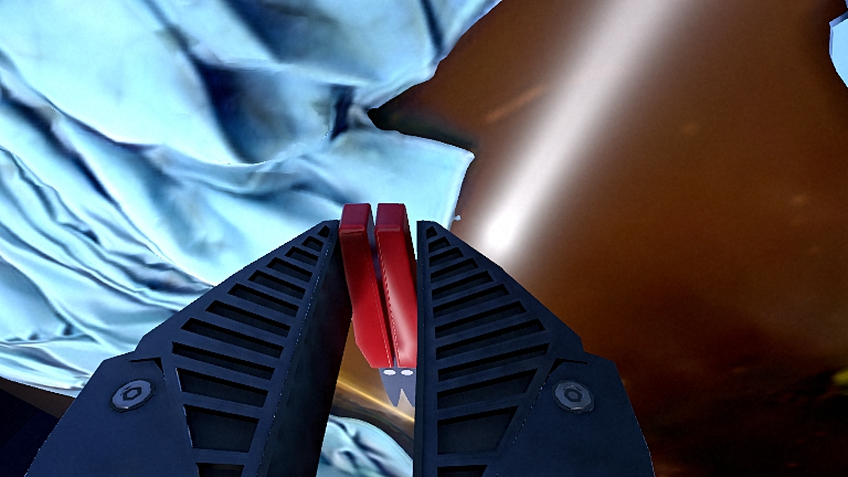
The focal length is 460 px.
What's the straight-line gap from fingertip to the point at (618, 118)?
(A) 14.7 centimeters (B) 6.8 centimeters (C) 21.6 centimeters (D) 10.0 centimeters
(A) 14.7 centimeters
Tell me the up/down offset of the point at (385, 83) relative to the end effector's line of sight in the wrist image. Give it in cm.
Up: 1.6 centimeters
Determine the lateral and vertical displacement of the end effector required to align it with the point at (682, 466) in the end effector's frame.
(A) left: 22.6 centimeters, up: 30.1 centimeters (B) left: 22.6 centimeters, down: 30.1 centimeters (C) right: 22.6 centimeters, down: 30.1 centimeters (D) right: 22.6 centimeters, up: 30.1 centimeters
(C) right: 22.6 centimeters, down: 30.1 centimeters
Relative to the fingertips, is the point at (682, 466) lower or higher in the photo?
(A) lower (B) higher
(A) lower
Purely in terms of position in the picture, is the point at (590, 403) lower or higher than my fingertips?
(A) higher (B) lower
(B) lower
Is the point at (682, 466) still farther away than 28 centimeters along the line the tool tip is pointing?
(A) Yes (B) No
(B) No
